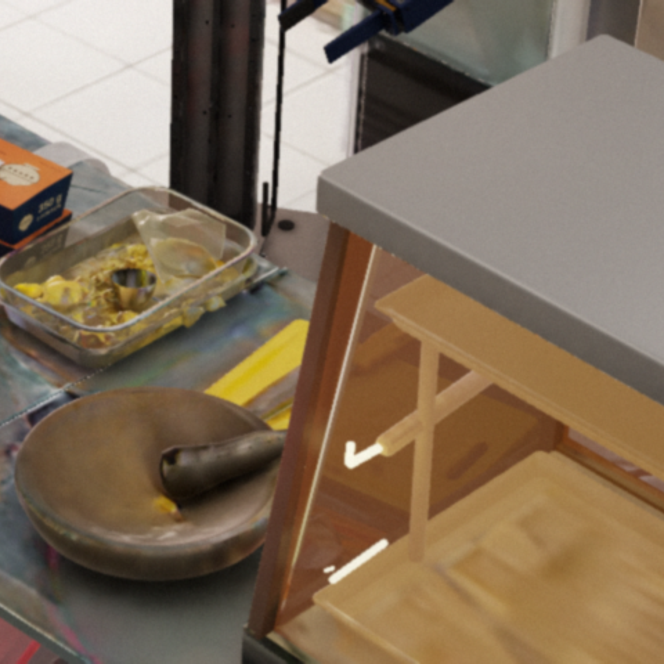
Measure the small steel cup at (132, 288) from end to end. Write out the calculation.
Physical size ≈ 5.1 cm
Edge pixels: (112, 288), (154, 288)
Size in the image = 154 - 112 = 42 px
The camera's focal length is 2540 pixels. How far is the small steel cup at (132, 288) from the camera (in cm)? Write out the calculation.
Distance = focal length × physical size / size in the image = 2540 × 5.1 / 42 = 308.4 cm
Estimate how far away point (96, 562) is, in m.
2.66
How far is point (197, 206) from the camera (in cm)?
320.2
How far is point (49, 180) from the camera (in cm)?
312.3
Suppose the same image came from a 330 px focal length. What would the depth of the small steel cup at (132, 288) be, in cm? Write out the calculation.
Distance = focal length × physical size / size in the image = 330 × 5.1 / 42 = 40.1 cm
